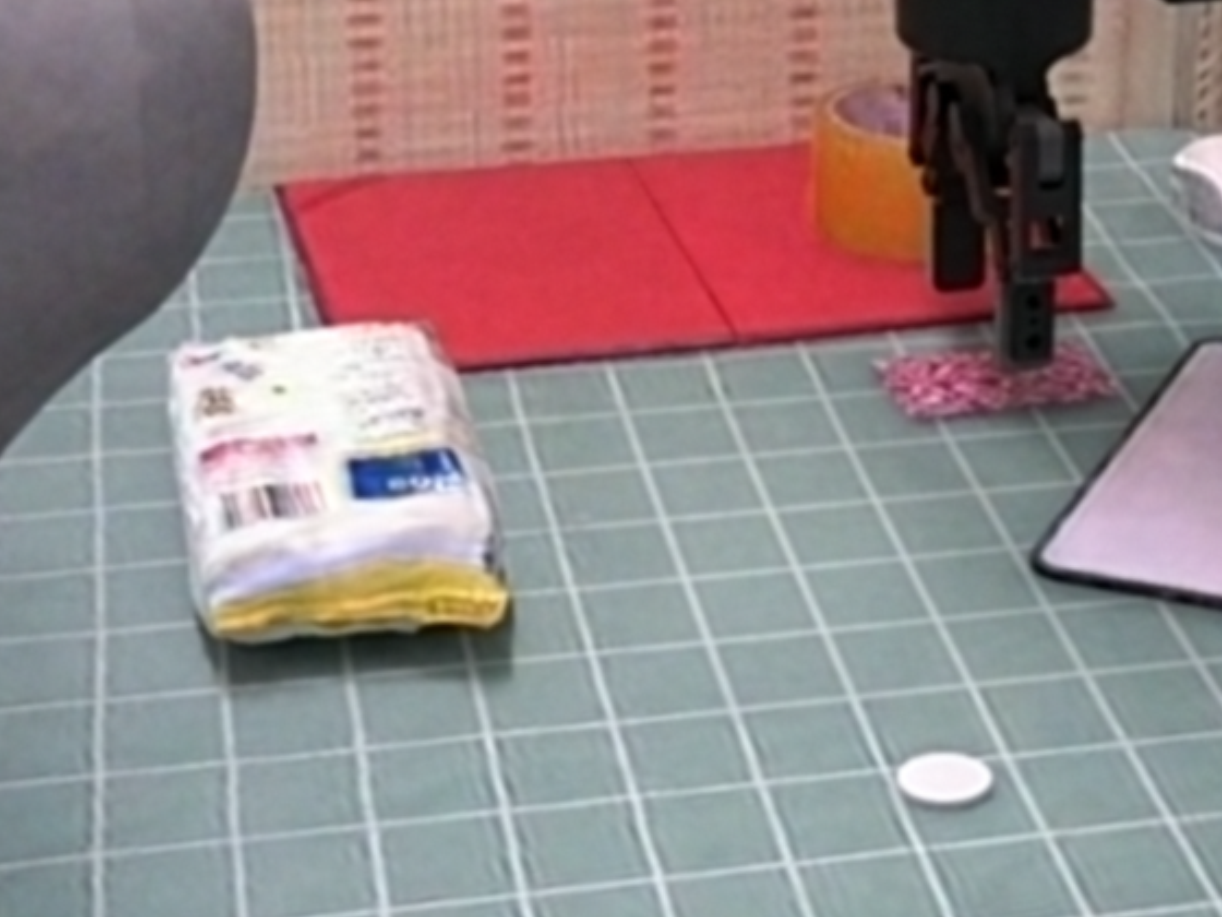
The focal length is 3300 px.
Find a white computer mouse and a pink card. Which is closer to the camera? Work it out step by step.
White computer mouse: pixel (1214, 180), depth ≈ 144.3 cm
Pink card: pixel (972, 385), depth ≈ 128.7 cm
Comparison: 128.7 < 144.3
Answer: pink card
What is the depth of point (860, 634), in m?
1.10
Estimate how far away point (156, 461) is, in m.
1.20
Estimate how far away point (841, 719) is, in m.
1.04
